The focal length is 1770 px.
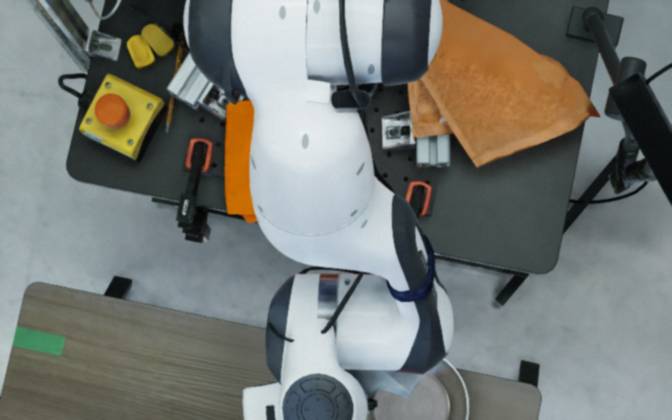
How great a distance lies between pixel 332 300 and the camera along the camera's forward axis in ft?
5.731

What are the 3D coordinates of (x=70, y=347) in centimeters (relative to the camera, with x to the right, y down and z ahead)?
(-31.7, 16.5, 211.6)

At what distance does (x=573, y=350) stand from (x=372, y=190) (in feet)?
4.201

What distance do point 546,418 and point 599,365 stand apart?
0.118 metres

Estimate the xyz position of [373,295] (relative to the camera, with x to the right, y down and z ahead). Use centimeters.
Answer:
(3.7, 8.4, 174.8)

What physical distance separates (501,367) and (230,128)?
2.758ft

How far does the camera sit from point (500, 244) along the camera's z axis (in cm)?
210.3

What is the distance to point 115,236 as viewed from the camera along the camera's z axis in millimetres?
2847

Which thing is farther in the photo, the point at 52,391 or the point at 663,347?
the point at 663,347

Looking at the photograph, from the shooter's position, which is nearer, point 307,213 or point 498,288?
point 307,213

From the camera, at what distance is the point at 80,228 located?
285.1cm

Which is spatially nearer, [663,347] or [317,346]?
[317,346]

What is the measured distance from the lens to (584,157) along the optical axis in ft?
9.203

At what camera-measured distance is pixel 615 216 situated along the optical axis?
2.789 metres

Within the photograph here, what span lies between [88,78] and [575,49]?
59.0cm

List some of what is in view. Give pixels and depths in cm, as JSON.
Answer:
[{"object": "large orange towel", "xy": [508, 84], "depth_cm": 206.3}, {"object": "yellow emergency stop box", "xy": [113, 108], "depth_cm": 204.3}, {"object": "clamp", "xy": [199, 229], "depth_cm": 217.2}]

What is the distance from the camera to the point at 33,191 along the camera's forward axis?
9.391 feet

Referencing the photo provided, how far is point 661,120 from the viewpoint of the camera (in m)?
1.798
